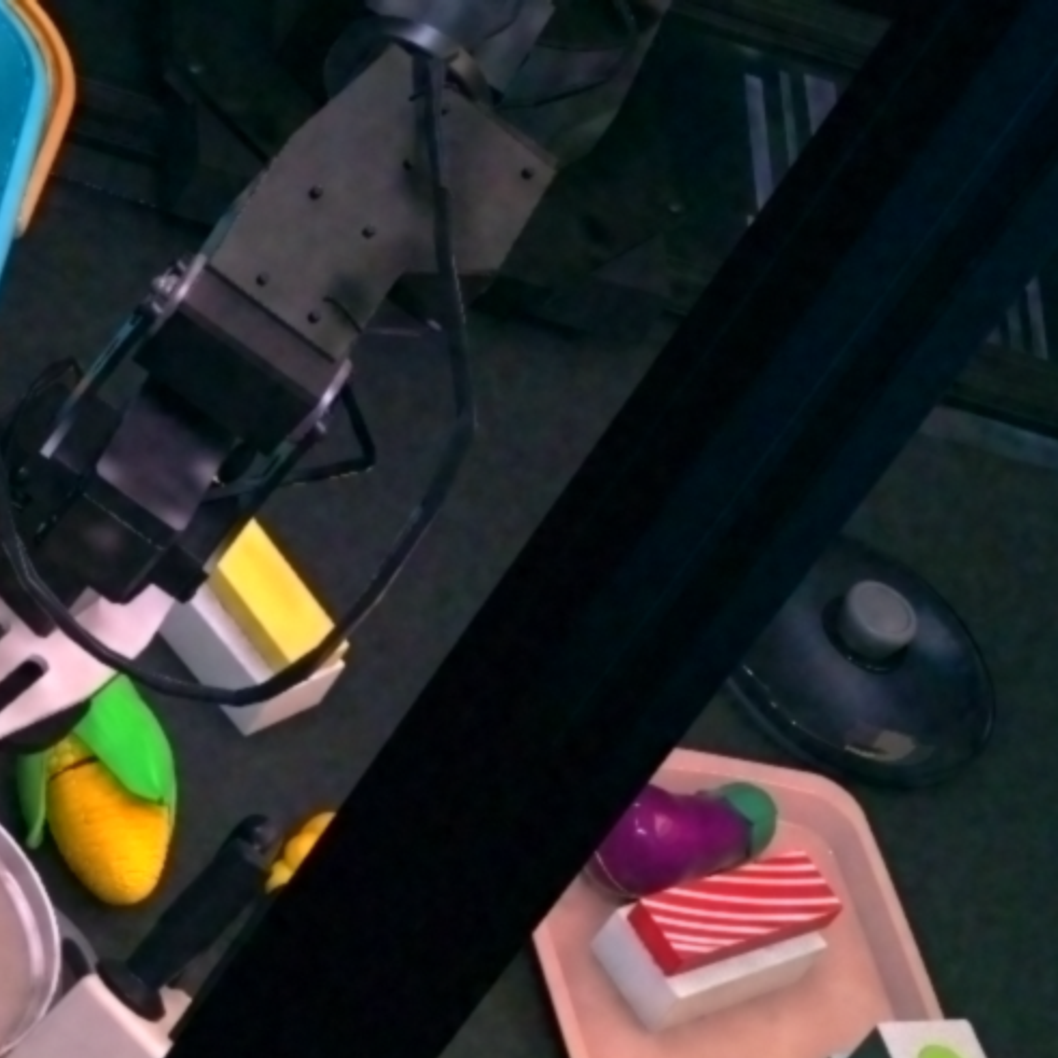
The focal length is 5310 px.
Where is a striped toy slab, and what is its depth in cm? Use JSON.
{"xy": [727, 908], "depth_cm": 171.5}
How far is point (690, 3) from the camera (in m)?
2.067
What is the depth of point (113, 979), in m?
1.455
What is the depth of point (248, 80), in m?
1.867
